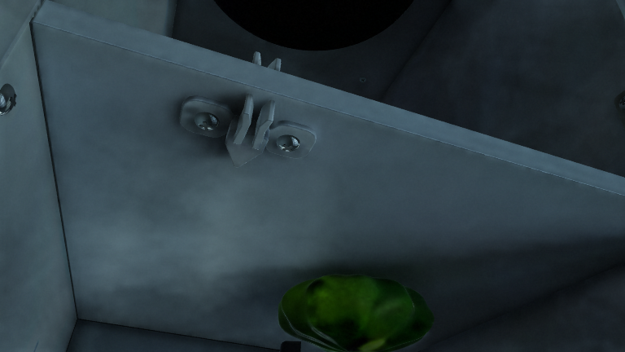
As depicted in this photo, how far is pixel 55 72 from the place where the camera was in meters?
0.135

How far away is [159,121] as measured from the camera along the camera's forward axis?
0.492 ft

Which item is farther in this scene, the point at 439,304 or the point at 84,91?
the point at 439,304

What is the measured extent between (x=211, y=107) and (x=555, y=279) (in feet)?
0.607

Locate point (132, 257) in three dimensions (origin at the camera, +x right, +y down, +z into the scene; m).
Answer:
(-0.090, 0.040, 0.240)

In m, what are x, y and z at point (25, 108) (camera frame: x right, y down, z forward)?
(-0.079, -0.019, 0.133)

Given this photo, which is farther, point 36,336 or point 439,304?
point 439,304

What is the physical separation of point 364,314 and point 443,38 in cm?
30.7

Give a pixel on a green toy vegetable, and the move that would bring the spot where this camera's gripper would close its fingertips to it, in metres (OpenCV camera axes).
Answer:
(358, 307), offset (-0.007, -0.005, 0.054)

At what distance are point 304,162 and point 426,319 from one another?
0.344 feet

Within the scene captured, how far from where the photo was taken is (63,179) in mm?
182

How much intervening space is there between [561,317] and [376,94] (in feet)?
1.151

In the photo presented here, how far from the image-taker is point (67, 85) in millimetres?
139

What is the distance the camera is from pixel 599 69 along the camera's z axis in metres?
0.253

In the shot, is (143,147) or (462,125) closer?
(143,147)

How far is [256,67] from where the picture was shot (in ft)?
0.455

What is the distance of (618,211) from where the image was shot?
6.97 inches

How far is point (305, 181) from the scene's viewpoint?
0.173 metres
